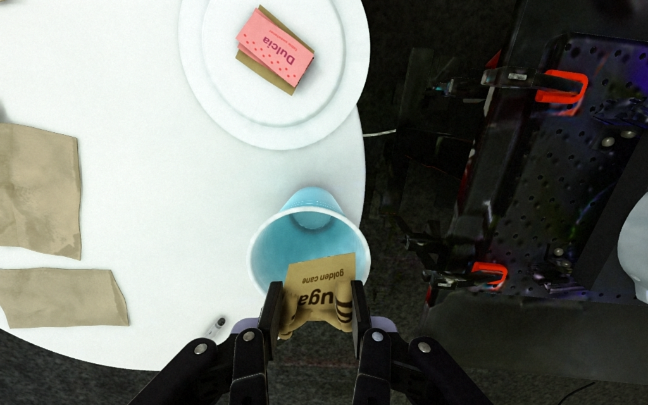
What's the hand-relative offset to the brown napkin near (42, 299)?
38.0 cm left, 13.0 cm down and 14.4 cm forward
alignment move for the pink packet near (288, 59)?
2.7 cm left and 15.5 cm up
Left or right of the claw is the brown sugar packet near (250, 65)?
left
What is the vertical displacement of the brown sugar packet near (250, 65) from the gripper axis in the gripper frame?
15.2 cm up
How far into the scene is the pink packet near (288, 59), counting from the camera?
about 22.0 cm
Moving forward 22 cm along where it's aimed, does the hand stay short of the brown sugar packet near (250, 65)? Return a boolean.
false
